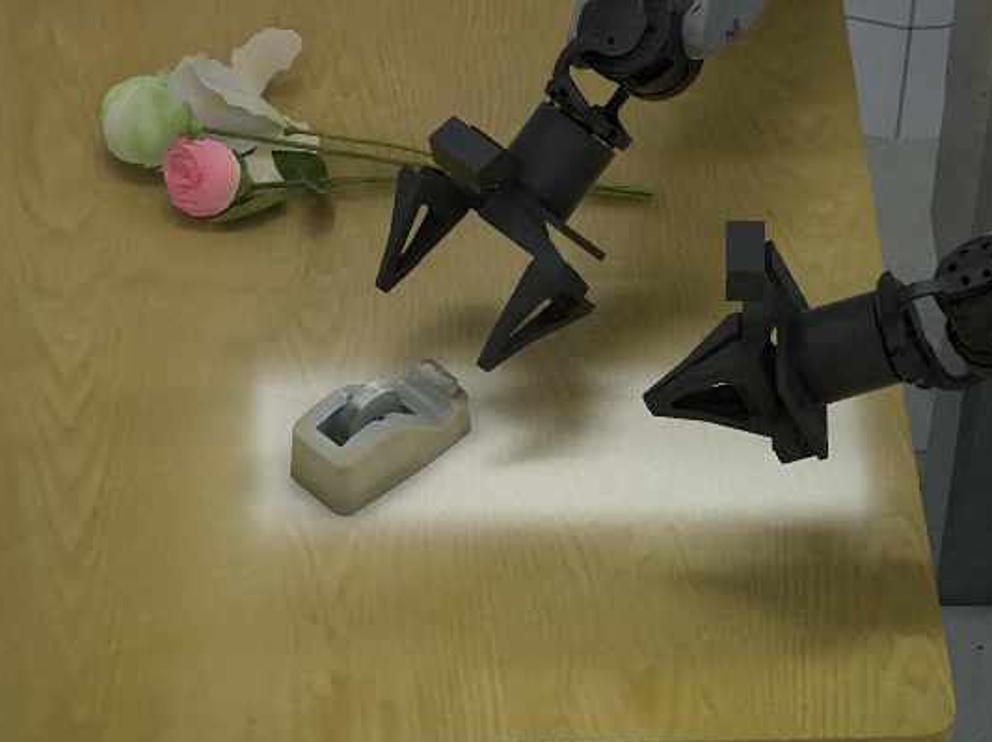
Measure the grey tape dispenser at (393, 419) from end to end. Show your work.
Real size ≈ 12.0 cm
Opposite edges: (298, 483), (457, 377)
Size in the image = √((457 - 298)² + (483 - 377)²) = 191 px
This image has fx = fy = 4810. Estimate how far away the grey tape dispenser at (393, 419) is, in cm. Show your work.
Depth = focal length × real size / size in the image = 4810 × 12.0 / 191 = 302.2 cm
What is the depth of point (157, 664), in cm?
288.1
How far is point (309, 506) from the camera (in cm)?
297.3
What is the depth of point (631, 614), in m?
2.919
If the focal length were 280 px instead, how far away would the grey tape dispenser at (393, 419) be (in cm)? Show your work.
Depth = focal length × real size / size in the image = 280 × 12.0 / 191 = 17.6 cm
